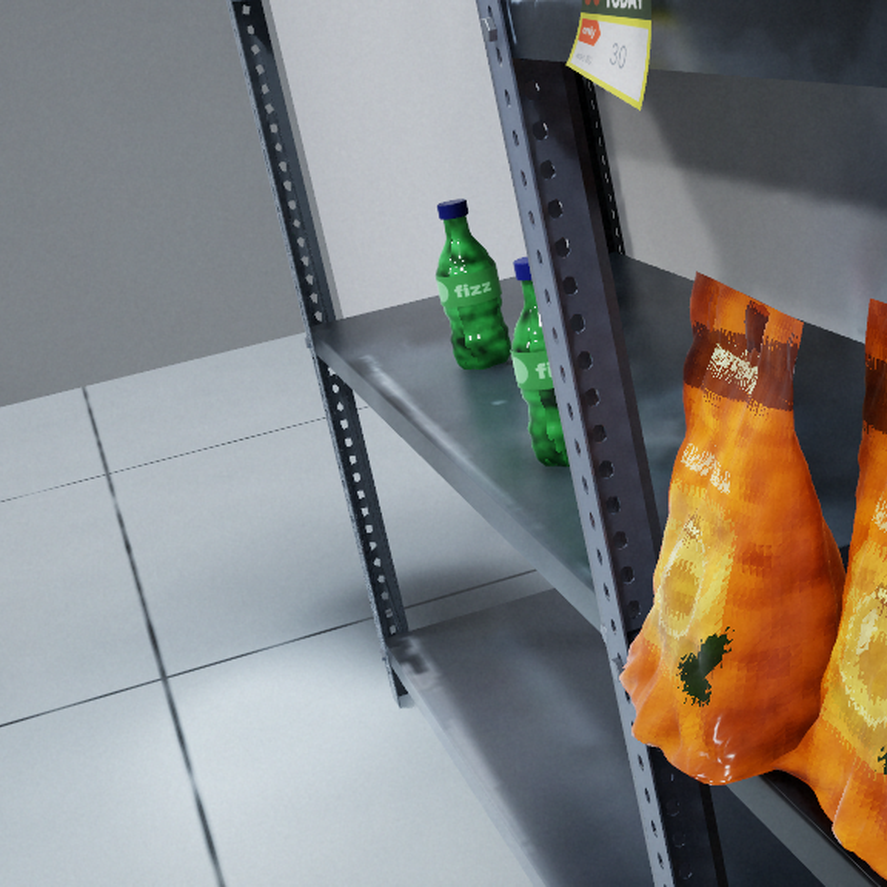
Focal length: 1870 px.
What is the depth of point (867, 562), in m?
0.84
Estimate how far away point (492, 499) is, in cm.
141.8
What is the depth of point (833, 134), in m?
1.62
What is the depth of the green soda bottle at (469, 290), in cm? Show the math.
True size ≈ 16.4 cm
Edge pixels: (450, 200), (486, 367)
Size in the image = √((486 - 450)² + (367 - 200)²) = 171 px
Distance = focal length × true size / size in the image = 1870 × 16.4 / 171 = 179.3 cm
